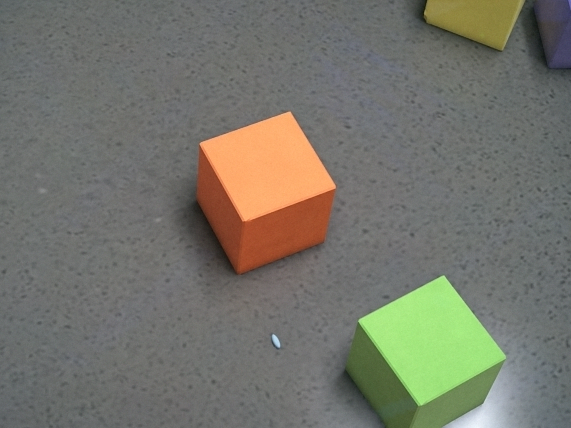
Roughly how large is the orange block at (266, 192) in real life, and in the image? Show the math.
Physical size ≈ 7.9 cm
Edges: (241, 128), (290, 254)
Apparent size = √((290 - 241)² + (254 - 128)²) = 135 px
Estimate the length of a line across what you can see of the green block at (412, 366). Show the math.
Physical size ≈ 7.7 cm
Edges: (366, 399), (479, 321)
Apparent size = √((479 - 366)² + (399 - 321)²) = 137 px
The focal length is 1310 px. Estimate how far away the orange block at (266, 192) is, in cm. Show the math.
Depth = focal length × physical size / apparent size = 1310 × 7.9 / 135 = 76.7 cm
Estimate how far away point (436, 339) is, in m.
0.669
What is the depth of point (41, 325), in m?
0.717
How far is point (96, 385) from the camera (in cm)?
70.0
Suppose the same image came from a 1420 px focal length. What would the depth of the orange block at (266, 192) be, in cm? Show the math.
Depth = focal length × physical size / apparent size = 1420 × 7.9 / 135 = 83.1 cm
